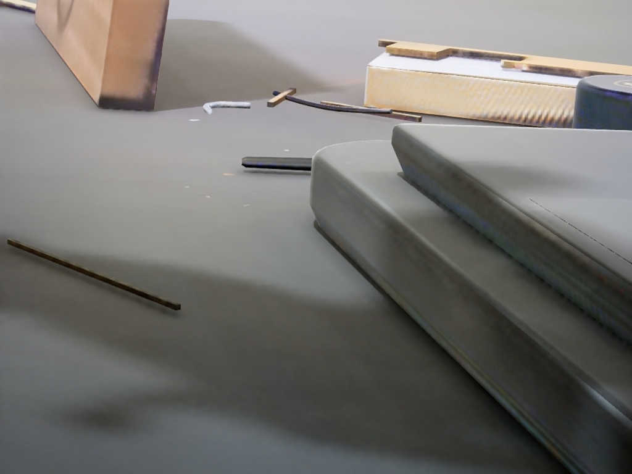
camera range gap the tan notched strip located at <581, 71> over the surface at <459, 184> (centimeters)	30.0
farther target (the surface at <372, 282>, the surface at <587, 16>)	surface at <587, 16>
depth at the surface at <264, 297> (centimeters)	41.8
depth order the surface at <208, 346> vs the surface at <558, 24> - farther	surface at <558, 24>
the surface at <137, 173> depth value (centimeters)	55.1
